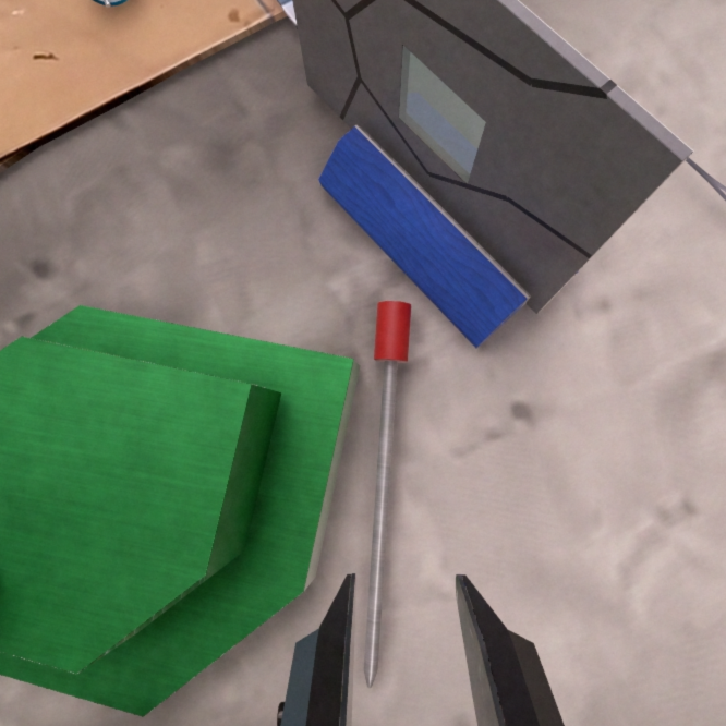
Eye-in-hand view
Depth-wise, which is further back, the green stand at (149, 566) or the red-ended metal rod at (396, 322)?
That's the red-ended metal rod.
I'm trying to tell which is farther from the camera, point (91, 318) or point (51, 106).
Point (51, 106) lies farther out.
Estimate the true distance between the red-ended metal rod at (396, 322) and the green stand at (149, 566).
Estimated: 13.2 cm.
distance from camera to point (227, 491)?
18.8 cm or so.
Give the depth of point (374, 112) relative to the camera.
It's 23.0 cm away.
